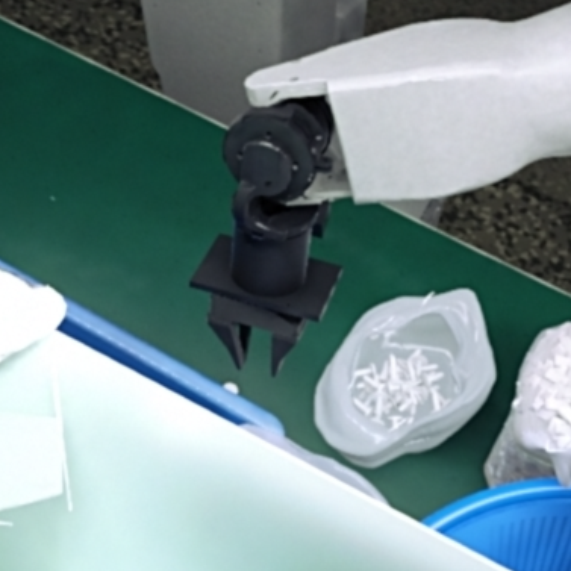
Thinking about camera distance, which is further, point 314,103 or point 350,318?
point 350,318

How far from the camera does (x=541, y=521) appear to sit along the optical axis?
31.76 inches

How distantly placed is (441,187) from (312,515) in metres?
0.250

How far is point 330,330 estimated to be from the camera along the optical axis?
1.012 metres

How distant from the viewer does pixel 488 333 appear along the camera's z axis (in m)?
1.012

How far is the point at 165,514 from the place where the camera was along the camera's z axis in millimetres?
534

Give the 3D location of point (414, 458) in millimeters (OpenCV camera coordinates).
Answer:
(120, 160, 954)

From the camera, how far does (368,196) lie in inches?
27.31

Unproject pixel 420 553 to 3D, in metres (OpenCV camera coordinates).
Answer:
(0.069, 0.137, 0.525)

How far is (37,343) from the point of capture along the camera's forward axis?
0.577m

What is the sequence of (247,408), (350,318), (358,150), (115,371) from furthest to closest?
(350,318) > (247,408) > (358,150) > (115,371)

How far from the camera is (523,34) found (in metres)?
0.654

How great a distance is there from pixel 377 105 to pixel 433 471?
419 mm

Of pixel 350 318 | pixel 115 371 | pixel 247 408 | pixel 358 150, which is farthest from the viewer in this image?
pixel 350 318

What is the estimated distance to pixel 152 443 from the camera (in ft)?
1.809

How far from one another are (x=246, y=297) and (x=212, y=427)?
0.223 meters

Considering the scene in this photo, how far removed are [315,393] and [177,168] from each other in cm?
28.8

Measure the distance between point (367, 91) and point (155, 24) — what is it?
64.3cm

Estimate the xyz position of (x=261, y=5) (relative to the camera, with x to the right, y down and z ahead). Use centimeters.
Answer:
(-2.5, -29.6, 110.2)

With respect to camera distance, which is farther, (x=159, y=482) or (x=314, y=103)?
(x=314, y=103)

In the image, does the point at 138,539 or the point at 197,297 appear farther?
the point at 197,297

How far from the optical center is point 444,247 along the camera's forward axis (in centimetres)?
105.6

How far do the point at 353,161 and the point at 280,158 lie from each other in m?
0.048
